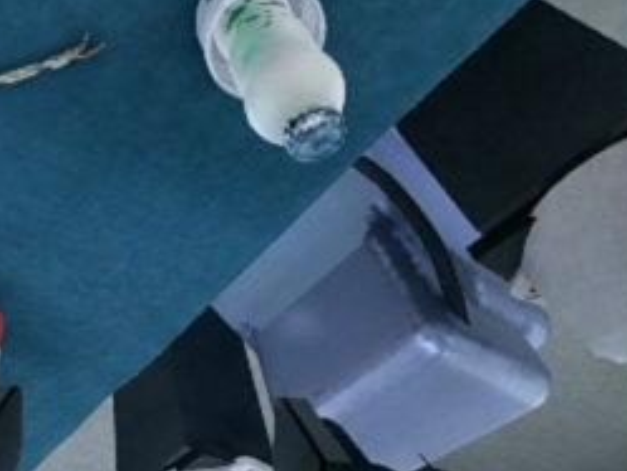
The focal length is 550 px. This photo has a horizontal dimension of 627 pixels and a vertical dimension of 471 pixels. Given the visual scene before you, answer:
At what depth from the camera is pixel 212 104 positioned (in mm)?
320

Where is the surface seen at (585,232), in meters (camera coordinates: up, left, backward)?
(0.000, -0.160, -0.429)

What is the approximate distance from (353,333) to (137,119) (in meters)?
0.321

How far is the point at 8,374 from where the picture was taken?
16.53 inches

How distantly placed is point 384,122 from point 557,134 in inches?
5.87

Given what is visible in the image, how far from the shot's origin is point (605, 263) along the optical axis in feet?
1.377

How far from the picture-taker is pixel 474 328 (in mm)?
554

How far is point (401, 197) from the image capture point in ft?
1.825

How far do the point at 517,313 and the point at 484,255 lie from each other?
21.6 centimetres

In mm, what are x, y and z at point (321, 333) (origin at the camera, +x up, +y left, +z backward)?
(-99, 3, -580)

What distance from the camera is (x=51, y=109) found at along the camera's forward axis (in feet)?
0.934

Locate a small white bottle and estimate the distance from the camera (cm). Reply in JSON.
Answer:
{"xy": [258, 28], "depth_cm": 23.7}

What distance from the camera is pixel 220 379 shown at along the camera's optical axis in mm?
706

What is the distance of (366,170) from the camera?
0.569 m
